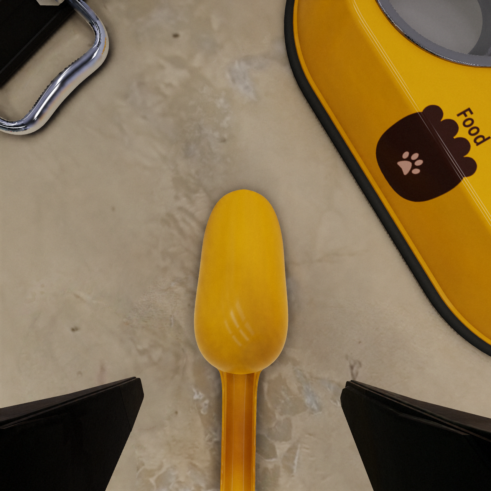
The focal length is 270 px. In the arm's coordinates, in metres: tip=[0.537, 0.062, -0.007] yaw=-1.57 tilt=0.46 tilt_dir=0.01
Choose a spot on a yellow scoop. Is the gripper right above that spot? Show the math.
Yellow scoop: at (251, 259)
Spot straight below the gripper: (241, 354)
Offset right in the picture ≈ 0.005 m
Offset up in the picture ≈ 0.049 m
Picture right, in the arm's axes = (cos(yaw), sin(yaw)) = (cos(-1.57), sin(-1.57)) = (0.001, -1.000)
Picture up, in the arm's axes = (-sin(yaw), cos(yaw)) = (1.000, 0.001)
Move = offset right × picture right + offset up × picture up = 0.005 × (0.001, -1.000) + 0.049 × (1.000, 0.001) = (0.049, -0.005) m
New position = tip + move = (0.537, 0.062) + (0.049, -0.005) = (0.586, 0.057) m
Length of the move = √(0.049² + (-0.005)²) = 0.049 m
Lined up (within 0.02 m)? 0.049 ≥ 0.02, so no
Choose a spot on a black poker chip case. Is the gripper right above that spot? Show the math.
Black poker chip case: at (20, 29)
Spot straight below the gripper: (241, 354)
Offset right in the picture ≈ -0.151 m
Offset up in the picture ≈ 0.204 m
Picture right, in the arm's axes = (cos(yaw), sin(yaw)) = (cos(-1.57), sin(-1.57)) = (0.001, -1.000)
Picture up, in the arm's axes = (-sin(yaw), cos(yaw)) = (1.000, 0.001)
Move = offset right × picture right + offset up × picture up = -0.151 × (0.001, -1.000) + 0.204 × (1.000, 0.001) = (0.204, 0.151) m
New position = tip + move = (0.537, 0.062) + (0.204, 0.151) = (0.741, 0.213) m
Length of the move = √(0.204² + 0.151²) = 0.254 m
Lined up (within 0.02 m)? 0.254 ≥ 0.02, so no
